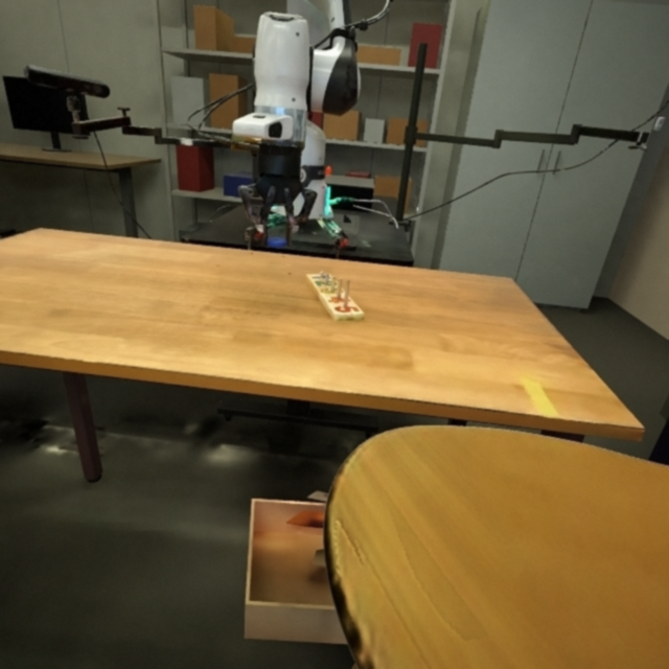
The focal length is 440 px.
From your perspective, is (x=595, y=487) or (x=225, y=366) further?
(x=225, y=366)

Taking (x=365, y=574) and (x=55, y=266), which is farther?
(x=55, y=266)

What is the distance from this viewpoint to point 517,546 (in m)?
0.321

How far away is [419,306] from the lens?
2.743 feet

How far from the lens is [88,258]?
0.931 metres

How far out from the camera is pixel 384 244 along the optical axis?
1265 mm

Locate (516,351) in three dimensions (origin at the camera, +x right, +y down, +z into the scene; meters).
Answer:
(0.288, 0.027, 0.692)

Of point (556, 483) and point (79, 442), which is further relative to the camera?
point (79, 442)

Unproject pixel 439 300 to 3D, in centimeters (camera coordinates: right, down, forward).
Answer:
(21.1, -6.8, 87.7)

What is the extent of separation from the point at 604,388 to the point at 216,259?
2.604 feet

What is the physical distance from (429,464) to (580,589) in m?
0.130

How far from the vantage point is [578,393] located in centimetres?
58.9

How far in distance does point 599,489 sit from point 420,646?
23.9cm

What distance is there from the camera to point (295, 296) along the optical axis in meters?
0.831

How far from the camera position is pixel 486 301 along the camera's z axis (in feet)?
2.936

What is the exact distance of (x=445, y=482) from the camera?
1.167ft

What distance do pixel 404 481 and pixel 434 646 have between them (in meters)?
0.113
